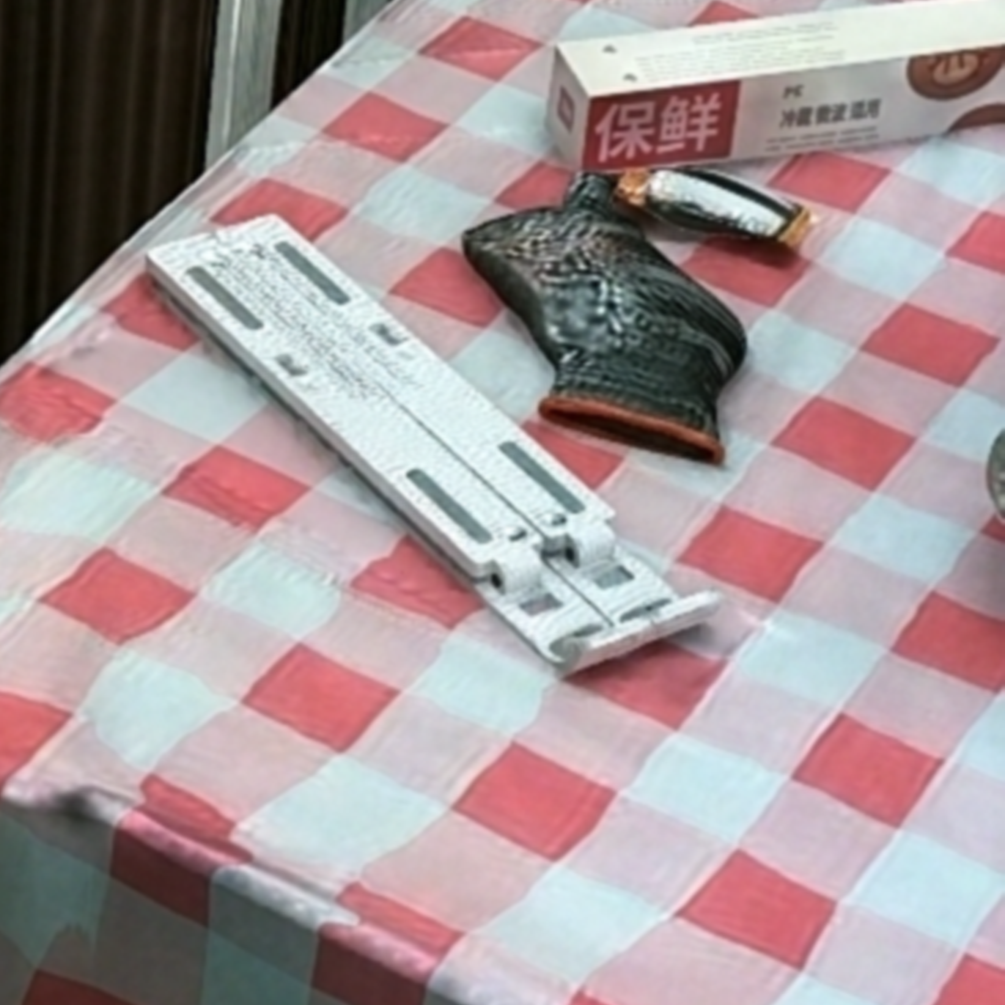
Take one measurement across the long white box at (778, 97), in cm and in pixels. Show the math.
True size ≈ 5.8 cm
Endpoints: (769, 16), (785, 156)
Size in the image = √((785 - 769)² + (156 - 16)²) = 141 px
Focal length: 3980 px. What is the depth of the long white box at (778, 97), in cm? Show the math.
Depth = focal length · true size / size in the image = 3980 · 5.8 / 141 = 163.7 cm
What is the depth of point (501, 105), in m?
1.625
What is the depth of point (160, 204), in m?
1.821
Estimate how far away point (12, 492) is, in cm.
138.7
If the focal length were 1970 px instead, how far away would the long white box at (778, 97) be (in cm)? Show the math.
Depth = focal length · true size / size in the image = 1970 · 5.8 / 141 = 81.0 cm
